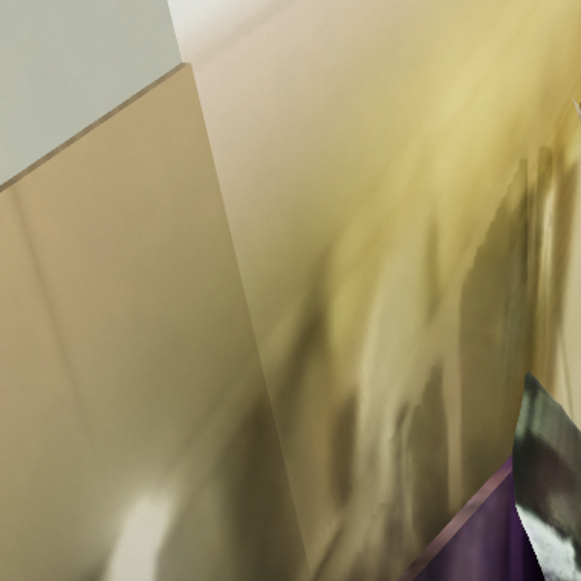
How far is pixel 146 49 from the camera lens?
261 mm

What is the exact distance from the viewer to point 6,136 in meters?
0.237

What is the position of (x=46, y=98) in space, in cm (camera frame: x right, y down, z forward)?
(-3.8, -3.0, 24.3)

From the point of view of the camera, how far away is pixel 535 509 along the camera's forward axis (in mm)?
247

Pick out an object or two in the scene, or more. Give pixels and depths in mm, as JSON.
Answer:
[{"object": "pointed flat utensil", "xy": [558, 460], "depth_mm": 263}]

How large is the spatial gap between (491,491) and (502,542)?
0.018 meters

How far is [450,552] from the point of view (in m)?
0.341

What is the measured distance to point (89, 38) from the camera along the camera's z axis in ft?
0.816

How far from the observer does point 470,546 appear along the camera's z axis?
35.0 cm

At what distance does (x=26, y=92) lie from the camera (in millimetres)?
239

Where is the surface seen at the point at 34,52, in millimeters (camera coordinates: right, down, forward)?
(-40, -37, 239)

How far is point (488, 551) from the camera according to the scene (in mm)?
360
